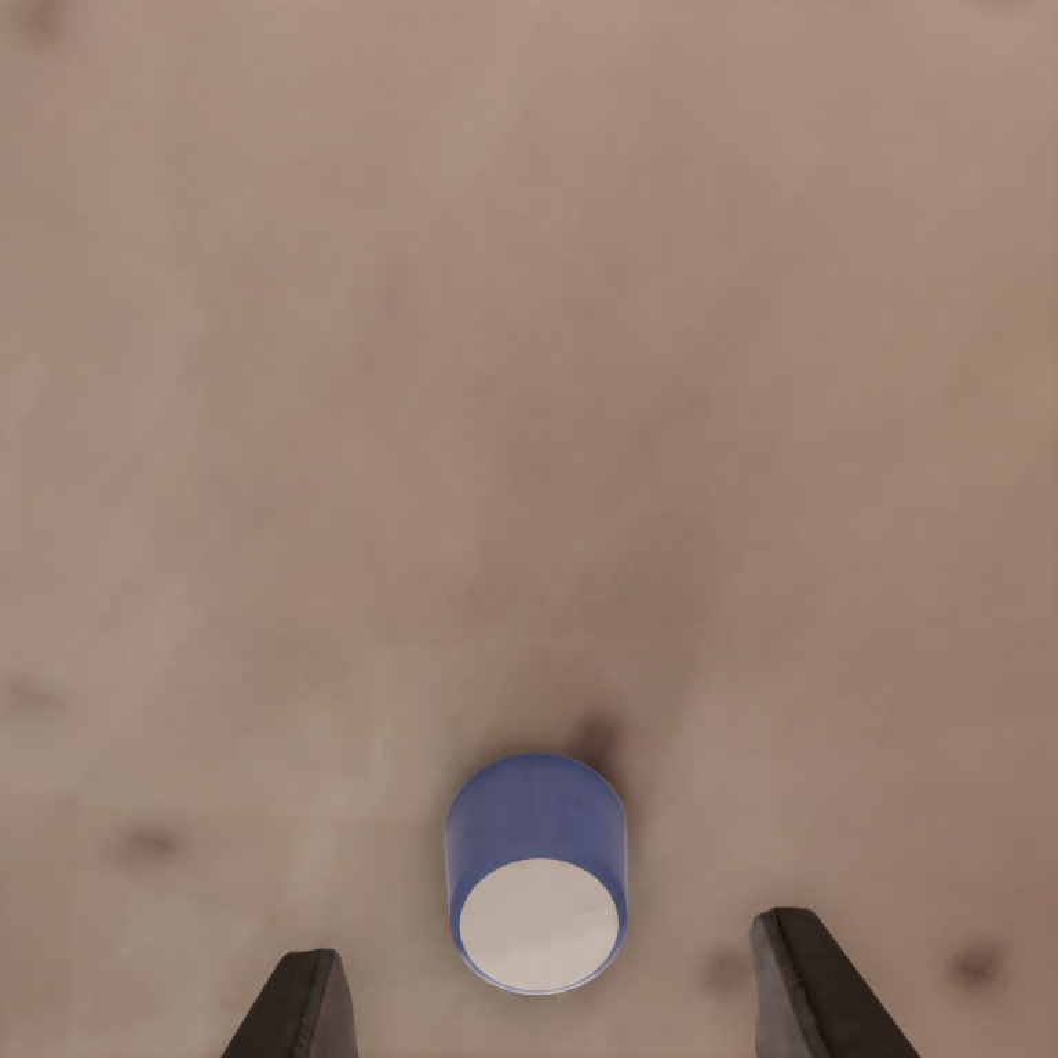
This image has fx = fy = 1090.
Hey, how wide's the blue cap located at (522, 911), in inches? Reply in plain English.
In reality, the blue cap located at (522, 911) is 0.7 in wide.

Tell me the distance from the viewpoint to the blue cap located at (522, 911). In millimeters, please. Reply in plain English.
Looking through the camera, the blue cap located at (522, 911) is about 103 mm away.

